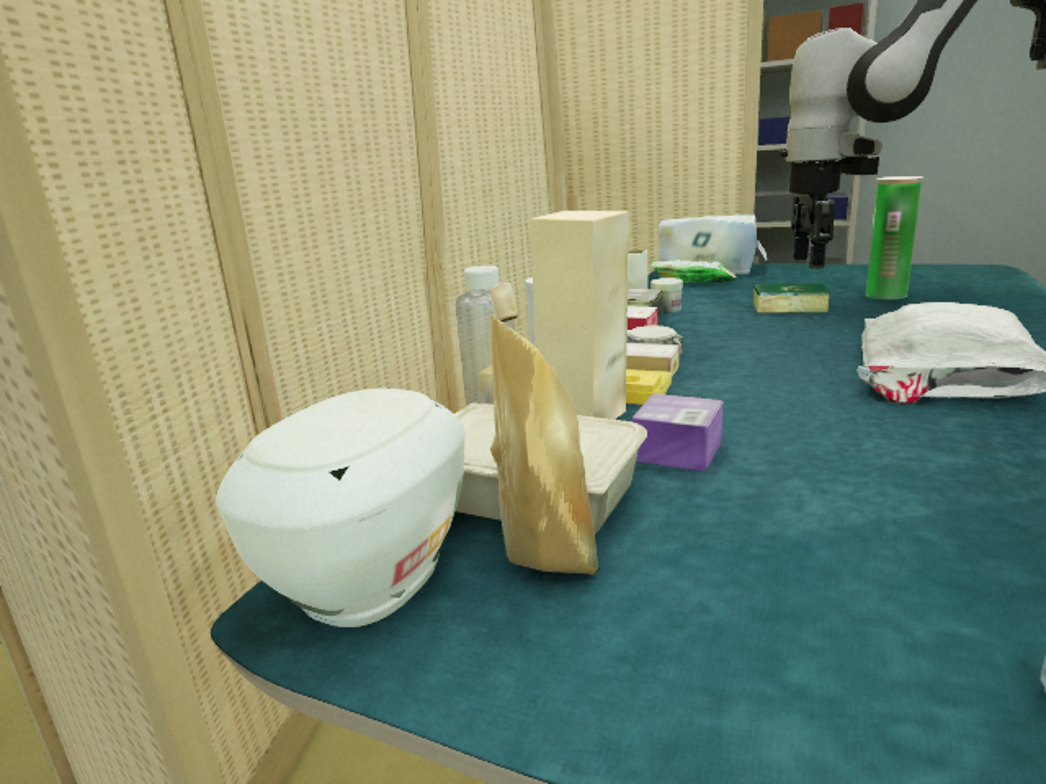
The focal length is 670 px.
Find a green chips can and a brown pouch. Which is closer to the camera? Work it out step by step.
Green chips can: pixel (896, 245), depth: about 110.2 cm
Brown pouch: pixel (548, 541), depth: about 43.6 cm
Comparison: 43.6 < 110.2
Closer: brown pouch
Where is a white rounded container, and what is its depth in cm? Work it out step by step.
Position in the image: (394, 463)
Edges: (277, 591), (426, 395)
Apparent size = sqrt((426 - 277)^2 + (591 - 395)^2) = 246 px
Actual size: about 15.5 cm
Distance from the camera = focal length * actual size / apparent size = 670 * 15.5 / 246 = 42.2 cm
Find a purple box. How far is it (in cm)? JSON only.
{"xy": [695, 422], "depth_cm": 59.3}
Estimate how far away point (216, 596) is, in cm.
100.9
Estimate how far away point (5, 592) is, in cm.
63.8
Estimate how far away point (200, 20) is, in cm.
95.6
